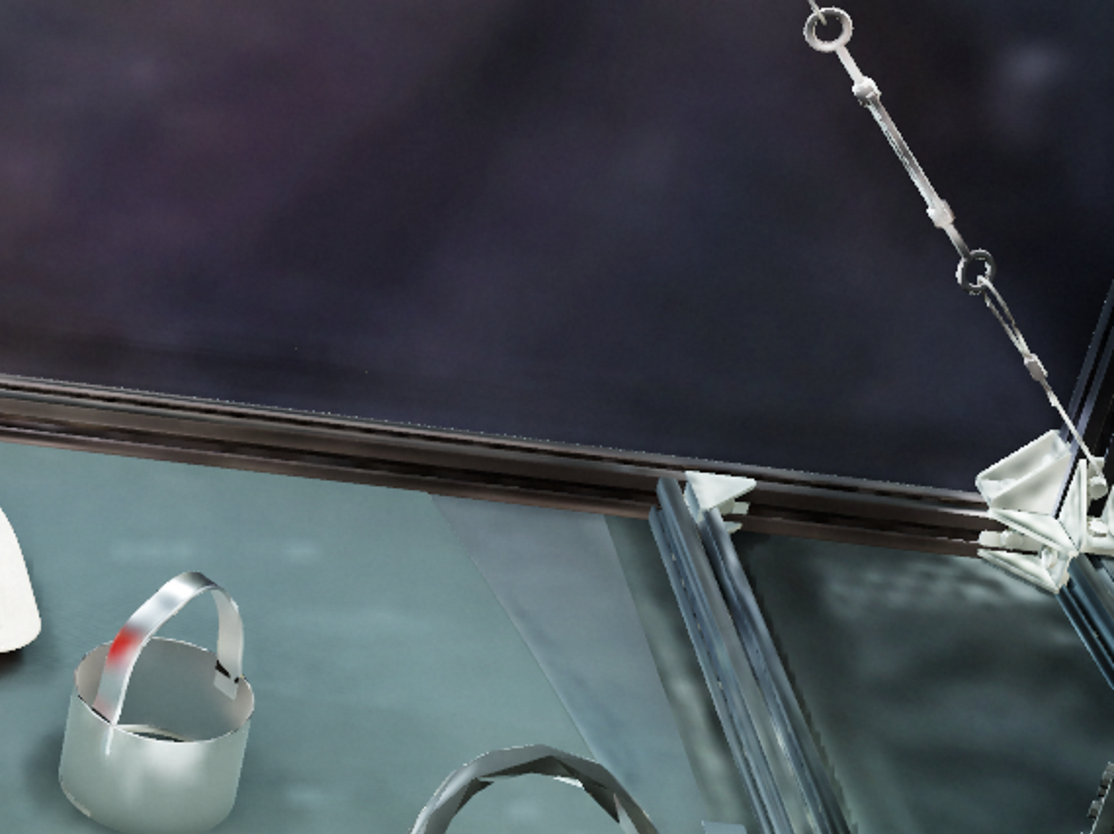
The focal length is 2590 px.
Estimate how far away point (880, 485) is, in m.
1.033
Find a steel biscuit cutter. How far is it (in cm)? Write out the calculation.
Location: (122, 688)
Edges: (72, 688), (252, 716)
Span in pixels = sqrt((252 - 72)^2 + (716 - 688)^2) = 182 px
Physical span: about 5.7 cm
Depth = focal length * physical span / span in pixels = 2590 * 5.7 / 182 = 81.1 cm
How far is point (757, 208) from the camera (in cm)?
98.0
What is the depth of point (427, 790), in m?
0.824
